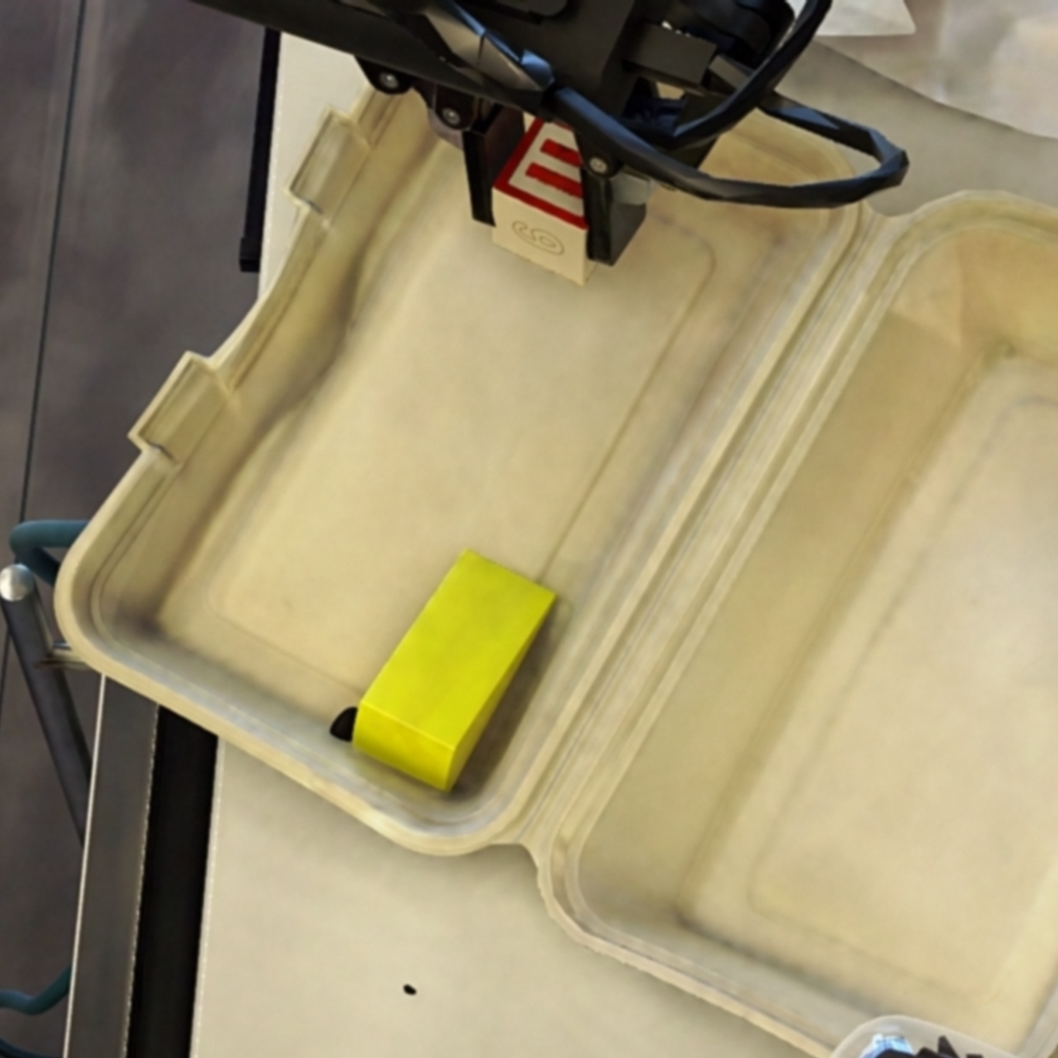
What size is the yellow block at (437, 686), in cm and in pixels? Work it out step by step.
True span ≈ 6.6 cm
Opposite edges: (393, 767), (504, 567)
Apparent span = √((504 - 393)² + (767 - 567)²) = 229 px
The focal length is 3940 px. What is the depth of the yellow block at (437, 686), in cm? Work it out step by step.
Distance from the camera = focal length × true span / apparent span = 3940 × 6.6 / 229 = 113.6 cm
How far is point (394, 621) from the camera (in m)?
1.09
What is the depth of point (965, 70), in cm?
118.8
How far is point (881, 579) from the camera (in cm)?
108.9
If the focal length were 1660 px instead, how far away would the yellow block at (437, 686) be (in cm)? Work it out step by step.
Distance from the camera = focal length × true span / apparent span = 1660 × 6.6 / 229 = 47.8 cm
